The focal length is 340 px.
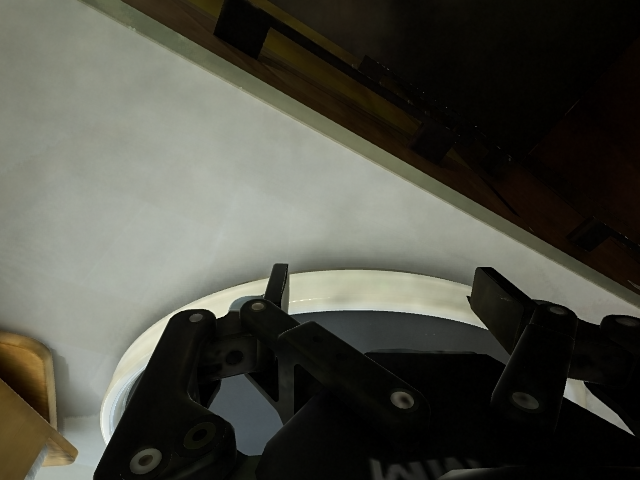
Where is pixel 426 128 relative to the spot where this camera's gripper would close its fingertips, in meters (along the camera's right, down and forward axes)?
(0.067, -0.116, 0.132)

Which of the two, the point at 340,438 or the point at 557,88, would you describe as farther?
the point at 557,88

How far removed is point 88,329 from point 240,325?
0.241m

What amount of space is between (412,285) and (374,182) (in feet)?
0.239

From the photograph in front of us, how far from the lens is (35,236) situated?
22.9 cm

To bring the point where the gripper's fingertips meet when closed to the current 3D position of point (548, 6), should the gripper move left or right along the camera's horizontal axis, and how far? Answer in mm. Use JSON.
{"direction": "right", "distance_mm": 555}

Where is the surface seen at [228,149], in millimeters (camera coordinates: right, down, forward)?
(-52, -51, 195)

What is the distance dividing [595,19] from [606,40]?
70mm

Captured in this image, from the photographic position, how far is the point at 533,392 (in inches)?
2.94

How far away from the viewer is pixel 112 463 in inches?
2.41

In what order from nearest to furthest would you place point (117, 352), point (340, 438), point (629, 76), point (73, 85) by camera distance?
1. point (340, 438)
2. point (73, 85)
3. point (117, 352)
4. point (629, 76)

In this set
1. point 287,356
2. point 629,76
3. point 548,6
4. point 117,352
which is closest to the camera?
point 287,356

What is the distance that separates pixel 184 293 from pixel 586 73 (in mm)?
1220

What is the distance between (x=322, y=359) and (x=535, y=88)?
119.2 centimetres

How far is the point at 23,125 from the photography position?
7.34 inches

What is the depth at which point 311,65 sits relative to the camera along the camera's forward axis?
402mm

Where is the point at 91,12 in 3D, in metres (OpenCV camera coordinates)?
(-0.105, -0.104, 0.157)

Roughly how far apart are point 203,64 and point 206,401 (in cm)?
15.8

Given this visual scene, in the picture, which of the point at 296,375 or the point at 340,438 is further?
the point at 296,375

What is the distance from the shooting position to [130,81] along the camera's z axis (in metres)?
0.174

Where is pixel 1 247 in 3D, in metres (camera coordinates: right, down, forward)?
(-0.217, 0.005, 0.234)

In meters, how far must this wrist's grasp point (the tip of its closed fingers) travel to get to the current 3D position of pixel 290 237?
0.078

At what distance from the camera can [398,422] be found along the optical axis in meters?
0.067

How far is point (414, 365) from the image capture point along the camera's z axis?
0.092 meters

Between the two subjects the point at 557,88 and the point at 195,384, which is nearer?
the point at 195,384

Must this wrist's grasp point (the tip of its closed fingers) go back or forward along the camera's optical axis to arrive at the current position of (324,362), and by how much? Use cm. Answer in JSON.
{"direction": "back", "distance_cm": 9.1}

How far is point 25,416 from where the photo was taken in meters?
0.299
